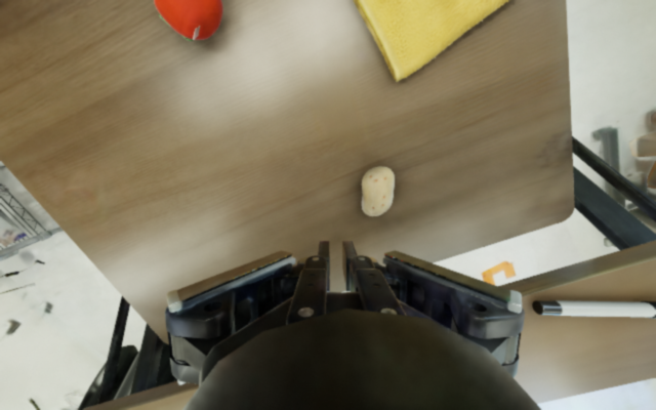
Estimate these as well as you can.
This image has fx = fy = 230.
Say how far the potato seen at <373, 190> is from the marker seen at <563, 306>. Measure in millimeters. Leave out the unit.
175
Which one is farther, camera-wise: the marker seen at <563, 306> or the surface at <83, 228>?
surface at <83, 228>
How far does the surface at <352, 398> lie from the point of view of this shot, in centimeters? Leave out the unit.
2.5
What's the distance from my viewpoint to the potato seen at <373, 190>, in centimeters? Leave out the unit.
25.0
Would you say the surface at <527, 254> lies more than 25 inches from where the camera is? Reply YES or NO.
YES
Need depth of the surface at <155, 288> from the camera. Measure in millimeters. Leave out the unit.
341
